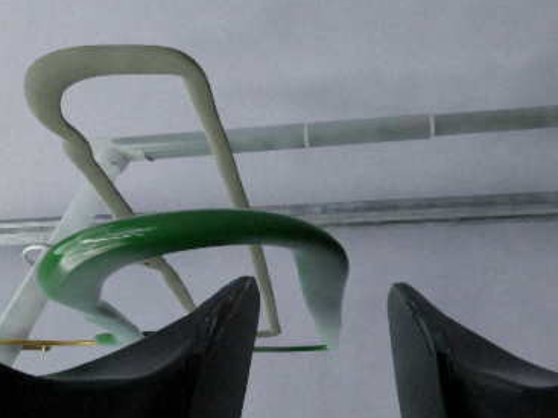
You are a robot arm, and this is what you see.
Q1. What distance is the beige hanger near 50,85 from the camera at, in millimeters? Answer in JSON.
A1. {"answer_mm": 180}

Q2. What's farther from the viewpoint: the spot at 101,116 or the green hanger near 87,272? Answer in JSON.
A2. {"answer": "spot at 101,116"}

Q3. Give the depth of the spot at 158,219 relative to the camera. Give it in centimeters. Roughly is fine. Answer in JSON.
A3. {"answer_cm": 6}

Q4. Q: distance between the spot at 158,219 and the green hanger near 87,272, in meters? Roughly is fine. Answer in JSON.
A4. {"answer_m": 0.02}

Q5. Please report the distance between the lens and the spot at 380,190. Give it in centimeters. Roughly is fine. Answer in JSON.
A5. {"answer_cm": 60}

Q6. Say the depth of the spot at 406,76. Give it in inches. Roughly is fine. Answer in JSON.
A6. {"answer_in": 19}

